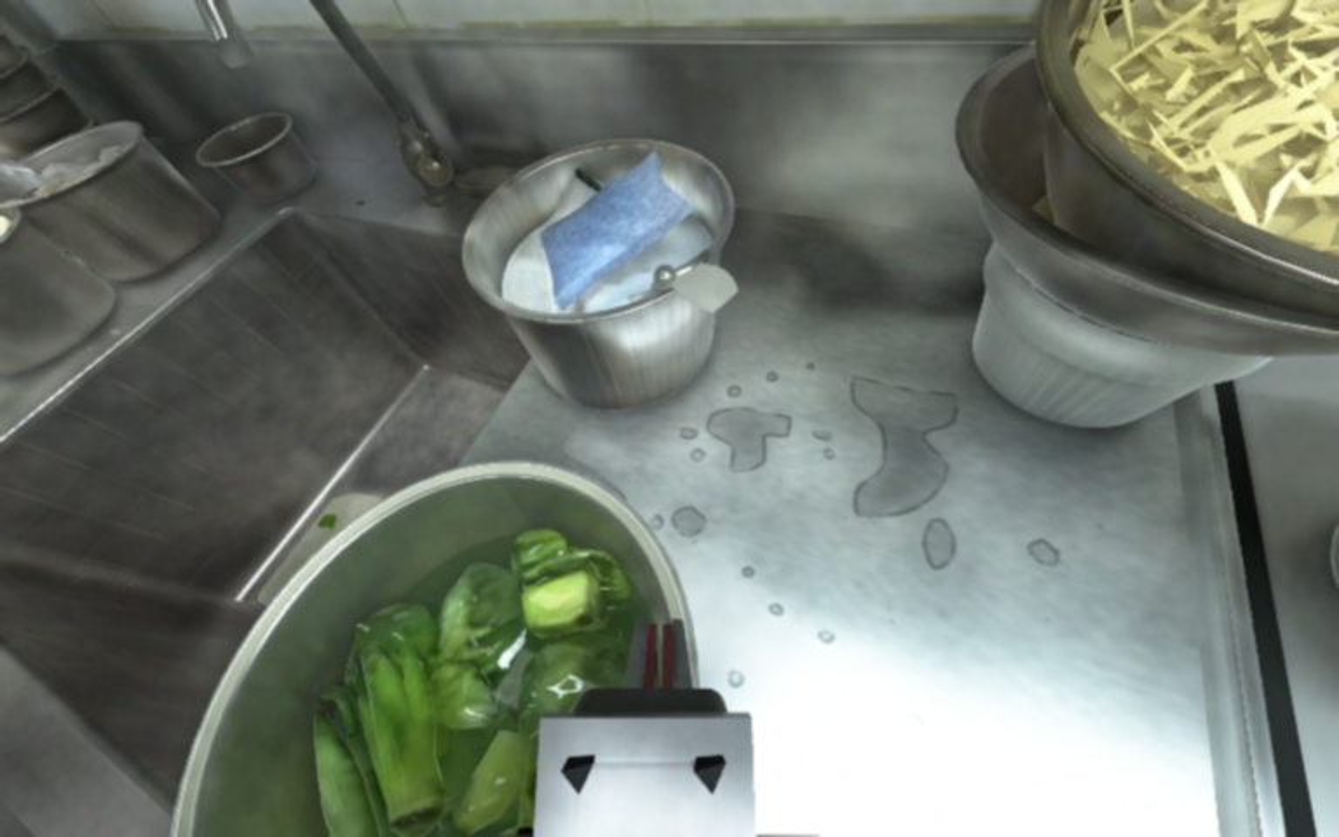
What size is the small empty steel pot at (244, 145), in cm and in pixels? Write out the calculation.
True size ~ 12.8 cm
Opposite edges: (236, 123), (274, 200)
Size in pixels = sqrt((274 - 236)**2 + (200 - 123)**2) = 86 px
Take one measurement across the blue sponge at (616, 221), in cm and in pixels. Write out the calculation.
True size ~ 10.0 cm
Opposite edges: (550, 272), (667, 184)
Size in pixels = sqrt((667 - 550)**2 + (272 - 184)**2) = 146 px
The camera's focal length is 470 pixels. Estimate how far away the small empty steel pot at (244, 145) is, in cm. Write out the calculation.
Distance = focal length * true size / size in pixels = 470 * 12.8 / 86 = 70.0 cm
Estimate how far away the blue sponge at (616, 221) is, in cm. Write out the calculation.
Distance = focal length * true size / size in pixels = 470 * 10.0 / 146 = 32.2 cm
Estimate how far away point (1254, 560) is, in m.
0.268
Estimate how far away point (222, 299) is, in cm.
62.8
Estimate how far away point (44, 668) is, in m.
0.361
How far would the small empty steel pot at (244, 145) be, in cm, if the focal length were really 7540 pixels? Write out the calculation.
Distance = focal length * true size / size in pixels = 7540 * 12.8 / 86 = 1122.2 cm
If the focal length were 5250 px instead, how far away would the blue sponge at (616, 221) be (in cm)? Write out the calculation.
Distance = focal length * true size / size in pixels = 5250 * 10.0 / 146 = 359.6 cm
